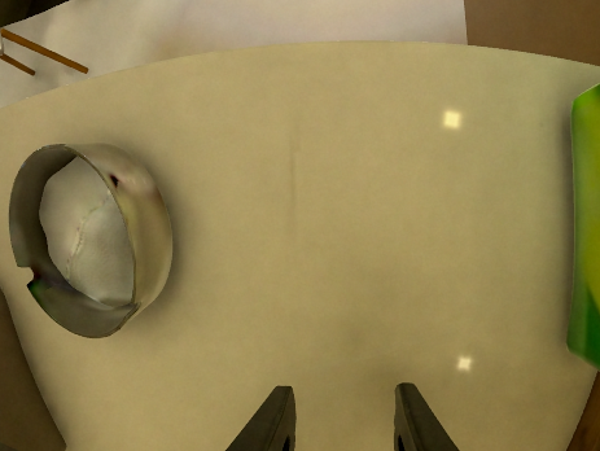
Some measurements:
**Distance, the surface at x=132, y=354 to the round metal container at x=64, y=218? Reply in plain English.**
It comes to 7.8 cm.

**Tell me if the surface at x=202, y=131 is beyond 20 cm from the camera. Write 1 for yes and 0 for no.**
0

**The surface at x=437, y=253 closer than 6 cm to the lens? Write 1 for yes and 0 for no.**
0

